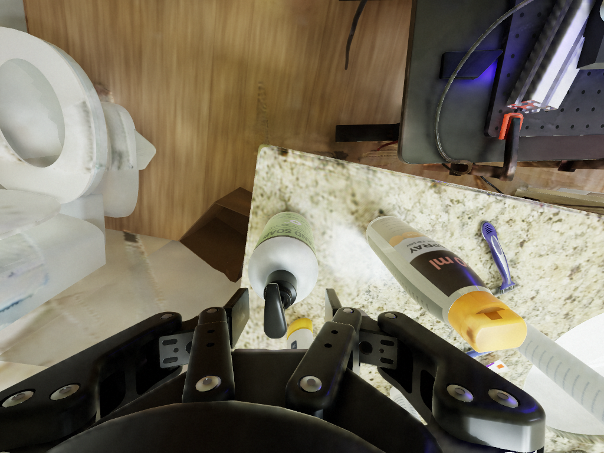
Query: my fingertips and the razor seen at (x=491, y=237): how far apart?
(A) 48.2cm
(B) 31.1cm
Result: (B)
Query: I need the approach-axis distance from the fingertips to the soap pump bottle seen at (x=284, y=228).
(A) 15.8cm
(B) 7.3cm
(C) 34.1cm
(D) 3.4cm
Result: (B)
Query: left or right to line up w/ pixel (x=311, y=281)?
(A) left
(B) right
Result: (B)
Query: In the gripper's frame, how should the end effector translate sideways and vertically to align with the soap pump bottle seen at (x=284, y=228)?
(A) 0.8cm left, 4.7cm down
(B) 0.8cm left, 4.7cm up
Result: (B)
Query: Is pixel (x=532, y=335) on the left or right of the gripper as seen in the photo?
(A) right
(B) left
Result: (A)
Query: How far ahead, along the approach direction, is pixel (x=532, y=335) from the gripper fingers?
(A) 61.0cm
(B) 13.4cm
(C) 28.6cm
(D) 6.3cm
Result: (B)
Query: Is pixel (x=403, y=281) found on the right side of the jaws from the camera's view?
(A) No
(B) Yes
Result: (B)
